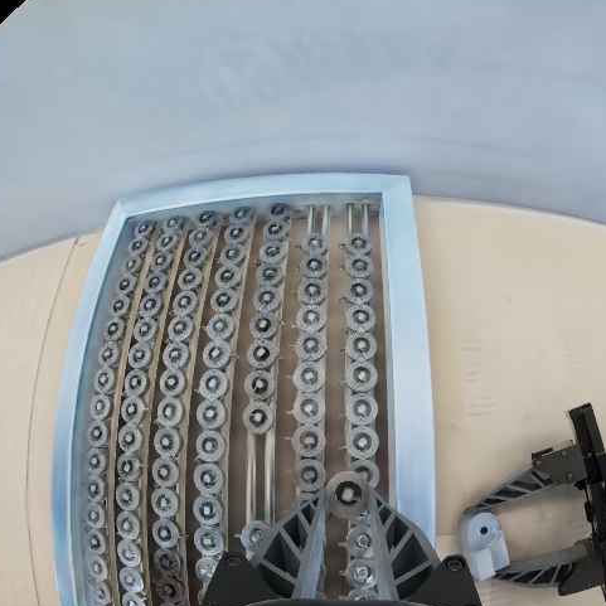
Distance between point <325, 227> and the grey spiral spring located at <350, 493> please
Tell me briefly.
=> About 0.215 metres.
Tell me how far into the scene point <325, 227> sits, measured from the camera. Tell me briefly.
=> It's 0.286 metres away.
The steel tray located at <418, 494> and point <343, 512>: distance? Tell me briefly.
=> Straight line: 0.070 metres.
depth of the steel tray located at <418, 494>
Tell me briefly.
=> It's roughly 0.168 metres from the lens.
